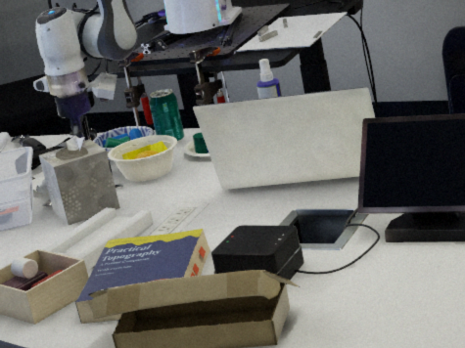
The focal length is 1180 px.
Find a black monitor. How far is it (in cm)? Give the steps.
Position in the image: (439, 171)
Edge pixels: (431, 115), (431, 242)
Size in the image = 242 - 115 = 127 px
True size ≈ 22.3 cm
Distance = focal length × true size / size in the image = 1180 × 22.3 / 127 = 207.2 cm
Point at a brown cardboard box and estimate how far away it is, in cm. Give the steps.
Position in the image: (155, 318)
Edge pixels: (119, 319), (289, 305)
Size in the image = √((289 - 119)² + (319 - 305)²) = 171 px
True size ≈ 27.2 cm
Distance = focal length × true size / size in the image = 1180 × 27.2 / 171 = 187.7 cm
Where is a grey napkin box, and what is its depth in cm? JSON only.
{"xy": [84, 161], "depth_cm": 237.6}
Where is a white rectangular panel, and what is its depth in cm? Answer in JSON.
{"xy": [293, 130], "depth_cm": 229.5}
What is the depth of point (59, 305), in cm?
202.7
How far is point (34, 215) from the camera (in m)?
2.483
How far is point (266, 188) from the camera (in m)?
2.409
